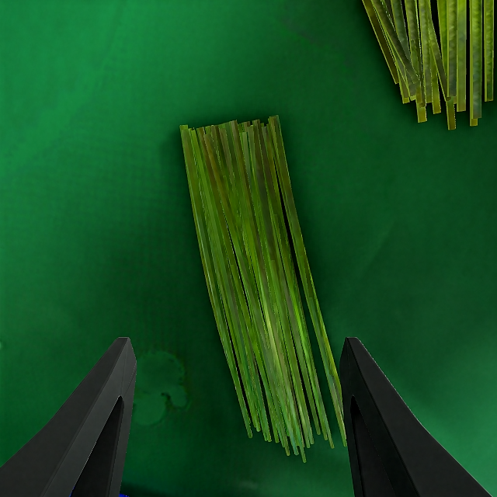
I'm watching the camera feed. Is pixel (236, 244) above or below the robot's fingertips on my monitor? Above.
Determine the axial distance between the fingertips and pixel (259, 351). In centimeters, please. 3.5 centimeters.
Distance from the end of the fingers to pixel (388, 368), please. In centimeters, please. 9.8 centimeters.
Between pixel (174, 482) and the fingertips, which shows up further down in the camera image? Pixel (174, 482).
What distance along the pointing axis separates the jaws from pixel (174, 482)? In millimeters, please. 8 millimeters.
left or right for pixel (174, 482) Left.
